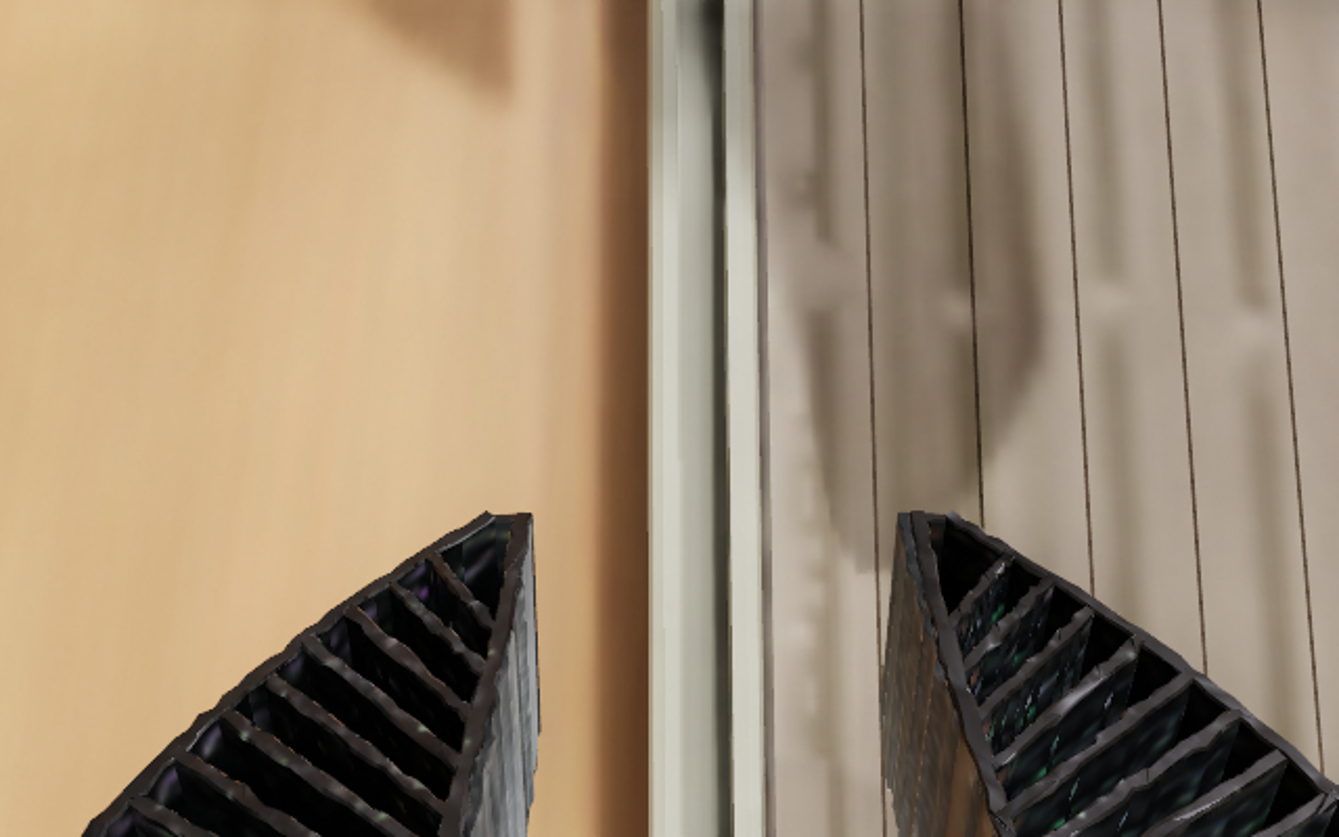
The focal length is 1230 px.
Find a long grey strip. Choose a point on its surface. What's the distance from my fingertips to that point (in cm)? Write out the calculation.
Where the fingertips would meet: at (710, 621), depth ≈ 10.9 cm
Long grey strip: at (706, 683), depth ≈ 12.9 cm
Ahead = object depth − fingertip depth = 12.9 − 10.9 = 2.0 cm
Right of the fingertips ≈ 0.0 cm
Down from the fingertips ≈ 1.0 cm
Straight-line distance = √(ahead² + right² + down²) = √(2.0² + 0.0² + 1.0²) = 2.2 cm
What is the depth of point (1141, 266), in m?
0.131
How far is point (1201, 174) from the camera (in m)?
0.133
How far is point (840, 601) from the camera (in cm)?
12.6
